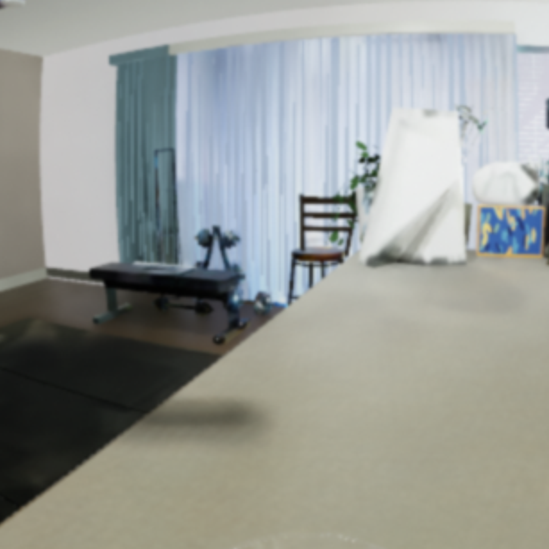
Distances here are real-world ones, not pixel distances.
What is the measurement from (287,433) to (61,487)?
6.80 inches

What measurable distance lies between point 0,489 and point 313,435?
1.734 metres

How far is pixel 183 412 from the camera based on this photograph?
0.400 m

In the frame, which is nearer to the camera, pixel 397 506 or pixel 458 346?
pixel 397 506

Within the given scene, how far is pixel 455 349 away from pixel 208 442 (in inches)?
11.83

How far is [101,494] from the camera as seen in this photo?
0.929ft

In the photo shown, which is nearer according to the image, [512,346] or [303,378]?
[303,378]

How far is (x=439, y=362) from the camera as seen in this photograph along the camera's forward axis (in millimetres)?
481

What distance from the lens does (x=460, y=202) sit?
0.911 m

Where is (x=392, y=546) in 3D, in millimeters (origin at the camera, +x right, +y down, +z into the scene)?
(59, 150, 232)

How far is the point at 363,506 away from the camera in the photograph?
0.269 m

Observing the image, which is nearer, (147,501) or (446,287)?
(147,501)

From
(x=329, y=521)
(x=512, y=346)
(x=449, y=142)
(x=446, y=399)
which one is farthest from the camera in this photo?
(x=449, y=142)

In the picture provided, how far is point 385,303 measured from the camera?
28.05 inches

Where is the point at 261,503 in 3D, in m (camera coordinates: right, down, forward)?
(-0.011, 0.142, 0.279)

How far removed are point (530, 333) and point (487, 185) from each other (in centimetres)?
58.5

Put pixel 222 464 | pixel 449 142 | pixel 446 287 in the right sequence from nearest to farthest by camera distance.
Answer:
pixel 222 464 → pixel 446 287 → pixel 449 142

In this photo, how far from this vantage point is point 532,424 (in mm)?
336

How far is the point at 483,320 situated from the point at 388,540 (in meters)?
0.432

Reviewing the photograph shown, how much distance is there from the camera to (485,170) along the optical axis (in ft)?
3.355

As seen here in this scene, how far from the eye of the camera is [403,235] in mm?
939

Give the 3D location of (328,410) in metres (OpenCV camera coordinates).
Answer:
(0.043, 0.115, 0.397)

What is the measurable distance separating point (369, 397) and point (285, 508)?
166mm
